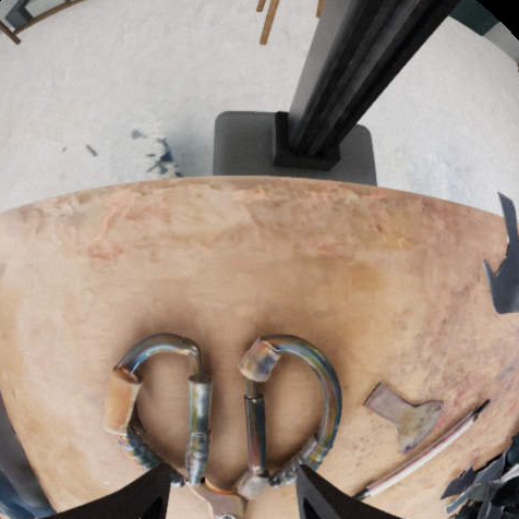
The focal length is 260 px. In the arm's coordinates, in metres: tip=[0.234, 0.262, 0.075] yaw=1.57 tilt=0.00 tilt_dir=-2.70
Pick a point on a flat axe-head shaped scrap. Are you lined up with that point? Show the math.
Flat axe-head shaped scrap: at (391, 405)
Going straight down, the gripper lands at: (234, 425)
Gap right in the picture ≈ 0.097 m
Gap up in the picture ≈ 0.006 m
Picture right, in the arm's axes = (cos(yaw), sin(yaw)) = (cos(1.57), sin(1.57)) = (0.001, 1.000)
Picture up, in the arm's axes = (-sin(yaw), cos(yaw)) = (-1.000, 0.001)
Move = gap right × picture right + gap up × picture up = 0.097 × (0.001, 1.000) + 0.006 × (-1.000, 0.001) = (-0.006, 0.097) m
Goal = tip + move = (0.234, 0.262) + (-0.006, 0.097) = (0.228, 0.359) m
Length of the move = √((-0.006)² + 0.097²) = 0.097 m
Lined up (within 0.02 m)? 0.097 ≥ 0.02, so no
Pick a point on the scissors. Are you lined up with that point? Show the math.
Scissors: at (268, 346)
Going straight down, the gripper lands at: (234, 425)
Gap right in the picture ≈ 0.016 m
Gap up in the picture ≈ 0.052 m
Picture right, in the arm's axes = (cos(yaw), sin(yaw)) = (cos(1.57), sin(1.57)) = (0.001, 1.000)
Picture up, in the arm's axes = (-sin(yaw), cos(yaw)) = (-1.000, 0.001)
Move = gap right × picture right + gap up × picture up = 0.016 × (0.001, 1.000) + 0.052 × (-1.000, 0.001) = (-0.052, 0.016) m
Goal = tip + move = (0.234, 0.262) + (-0.052, 0.016) = (0.182, 0.278) m
Length of the move = √((-0.052)² + 0.016²) = 0.054 m
Lined up (within 0.02 m)? 0.054 ≥ 0.02, so no
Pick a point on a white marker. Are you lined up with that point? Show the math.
White marker: at (407, 470)
Going straight down, the gripper lands at: (234, 425)
Gap right in the picture ≈ 0.125 m
Gap up in the picture ≈ -0.054 m
Picture right, in the arm's axes = (cos(yaw), sin(yaw)) = (cos(1.57), sin(1.57)) = (0.001, 1.000)
Picture up, in the arm's axes = (-sin(yaw), cos(yaw)) = (-1.000, 0.001)
Move = gap right × picture right + gap up × picture up = 0.125 × (0.001, 1.000) + (-0.054) × (-1.000, 0.001) = (0.054, 0.125) m
Goal = tip + move = (0.234, 0.262) + (0.054, 0.125) = (0.288, 0.387) m
Length of the move = √(0.054² + 0.125²) = 0.136 m
Lined up (within 0.02 m)? 0.136 ≥ 0.02, so no
